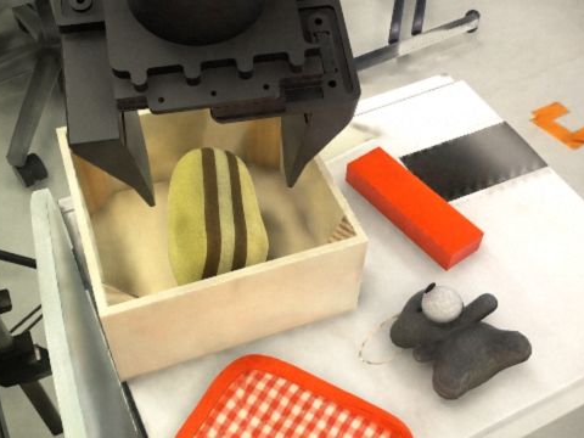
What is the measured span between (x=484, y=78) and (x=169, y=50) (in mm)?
1691

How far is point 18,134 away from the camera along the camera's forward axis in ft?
4.935

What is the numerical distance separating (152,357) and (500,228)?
222 millimetres

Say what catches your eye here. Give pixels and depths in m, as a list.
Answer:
- grey plushy (455,338): 0.345 m
- red block (374,175): 0.430 m
- office chair (31,170): 1.512 m
- white flat panel (77,358): 0.328 m

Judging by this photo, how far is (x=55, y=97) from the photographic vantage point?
5.750 feet

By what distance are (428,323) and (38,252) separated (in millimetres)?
201

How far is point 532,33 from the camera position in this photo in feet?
6.431

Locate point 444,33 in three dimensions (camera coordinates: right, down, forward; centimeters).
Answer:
(39.9, -48.5, 182.0)

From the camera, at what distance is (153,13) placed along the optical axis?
0.248 meters

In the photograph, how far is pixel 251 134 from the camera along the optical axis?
0.434 m

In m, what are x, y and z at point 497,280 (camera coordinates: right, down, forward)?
(0.118, 0.035, 0.400)

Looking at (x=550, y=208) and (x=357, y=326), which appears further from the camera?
(x=550, y=208)

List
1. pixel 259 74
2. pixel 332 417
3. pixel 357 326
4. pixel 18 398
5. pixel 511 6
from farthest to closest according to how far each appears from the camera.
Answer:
pixel 511 6, pixel 18 398, pixel 357 326, pixel 332 417, pixel 259 74

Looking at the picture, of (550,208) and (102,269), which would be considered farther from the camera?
(550,208)

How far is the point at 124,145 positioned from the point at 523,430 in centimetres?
23.2

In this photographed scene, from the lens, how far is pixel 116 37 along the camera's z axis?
0.854 feet

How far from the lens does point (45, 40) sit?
1.639 metres

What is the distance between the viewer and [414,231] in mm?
410
